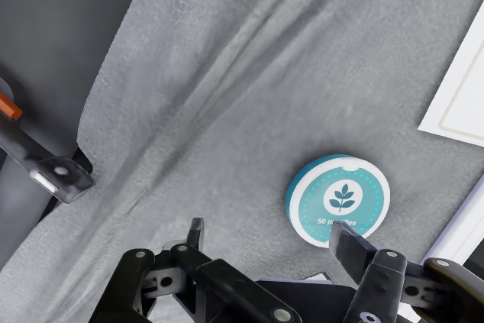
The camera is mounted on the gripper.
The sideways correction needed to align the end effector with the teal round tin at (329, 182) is 5 centimeters to the right.
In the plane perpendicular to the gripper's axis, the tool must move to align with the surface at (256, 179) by 0 centimeters to the left and 2 centimeters up.
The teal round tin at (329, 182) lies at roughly 18 centimeters from the camera.
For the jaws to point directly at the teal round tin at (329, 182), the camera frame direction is up.
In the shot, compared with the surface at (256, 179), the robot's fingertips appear lower.
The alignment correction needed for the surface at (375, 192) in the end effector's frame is 9 centimeters to the right and 2 centimeters up.
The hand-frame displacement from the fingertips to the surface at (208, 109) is 4 centimeters to the left, 8 centimeters up and 4 centimeters forward.
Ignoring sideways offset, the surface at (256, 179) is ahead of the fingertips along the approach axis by 4 centimeters.
